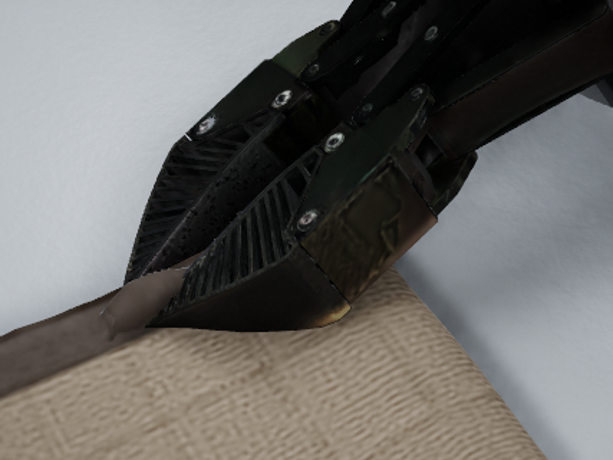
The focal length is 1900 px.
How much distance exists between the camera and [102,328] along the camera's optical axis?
48.8cm

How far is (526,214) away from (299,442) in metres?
0.11

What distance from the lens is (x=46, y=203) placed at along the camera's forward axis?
0.54 m

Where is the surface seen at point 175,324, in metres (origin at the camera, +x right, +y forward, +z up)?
(-0.033, 0.486, -0.024)

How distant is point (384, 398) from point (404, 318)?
0.077 feet

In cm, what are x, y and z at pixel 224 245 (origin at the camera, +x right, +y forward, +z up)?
(-2.1, 48.7, -0.4)

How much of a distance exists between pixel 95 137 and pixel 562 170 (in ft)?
0.45

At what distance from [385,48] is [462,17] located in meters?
0.03

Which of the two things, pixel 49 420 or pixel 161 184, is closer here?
pixel 49 420

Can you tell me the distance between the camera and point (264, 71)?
1.707ft

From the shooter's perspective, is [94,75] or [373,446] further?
[94,75]

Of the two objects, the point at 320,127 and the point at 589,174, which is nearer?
the point at 320,127

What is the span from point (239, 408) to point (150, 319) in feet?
0.11

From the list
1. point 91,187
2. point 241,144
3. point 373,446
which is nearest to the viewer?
point 373,446

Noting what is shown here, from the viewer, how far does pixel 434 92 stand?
48.1 centimetres

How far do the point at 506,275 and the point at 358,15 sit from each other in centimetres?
8.2

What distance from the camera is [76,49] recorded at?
0.58 meters

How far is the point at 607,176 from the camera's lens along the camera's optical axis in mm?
547

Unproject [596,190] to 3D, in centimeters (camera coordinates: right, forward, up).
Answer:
(8.3, 54.4, 1.1)

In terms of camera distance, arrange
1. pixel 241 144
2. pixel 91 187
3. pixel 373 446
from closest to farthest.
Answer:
pixel 373 446 < pixel 241 144 < pixel 91 187

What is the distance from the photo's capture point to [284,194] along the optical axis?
19.20 inches

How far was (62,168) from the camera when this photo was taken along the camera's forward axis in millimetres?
547

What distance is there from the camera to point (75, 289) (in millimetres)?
521
